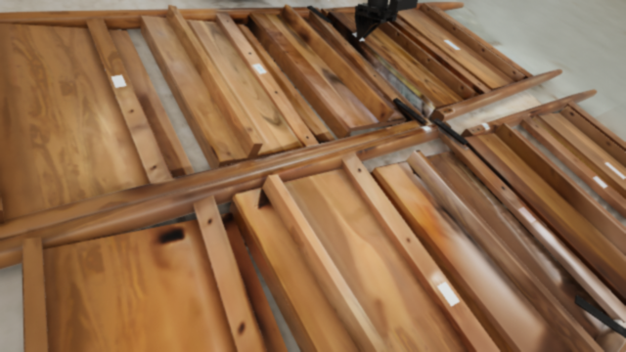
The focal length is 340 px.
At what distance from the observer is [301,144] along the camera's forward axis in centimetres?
76.7

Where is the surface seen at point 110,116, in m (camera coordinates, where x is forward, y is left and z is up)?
(0.673, 0.400, 0.117)

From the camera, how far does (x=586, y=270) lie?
28.25 inches

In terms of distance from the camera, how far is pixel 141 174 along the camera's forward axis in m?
0.611

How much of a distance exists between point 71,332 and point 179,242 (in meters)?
0.174

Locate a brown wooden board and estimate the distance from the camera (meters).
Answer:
[604,152], 1.119 meters

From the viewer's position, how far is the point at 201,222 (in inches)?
22.21

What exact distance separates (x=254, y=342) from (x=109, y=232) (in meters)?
0.279

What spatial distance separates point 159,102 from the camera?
750mm

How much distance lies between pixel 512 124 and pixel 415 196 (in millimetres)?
565

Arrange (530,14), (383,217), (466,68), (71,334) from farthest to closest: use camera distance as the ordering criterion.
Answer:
(530,14) → (466,68) → (383,217) → (71,334)

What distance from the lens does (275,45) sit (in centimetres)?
96.9

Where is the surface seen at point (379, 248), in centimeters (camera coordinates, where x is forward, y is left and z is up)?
(63.7, -12.3, -13.6)

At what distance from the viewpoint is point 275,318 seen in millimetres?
538

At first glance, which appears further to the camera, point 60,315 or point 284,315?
point 284,315

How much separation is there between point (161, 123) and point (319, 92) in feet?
1.241

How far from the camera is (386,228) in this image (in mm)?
664

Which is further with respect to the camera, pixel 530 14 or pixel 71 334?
pixel 530 14
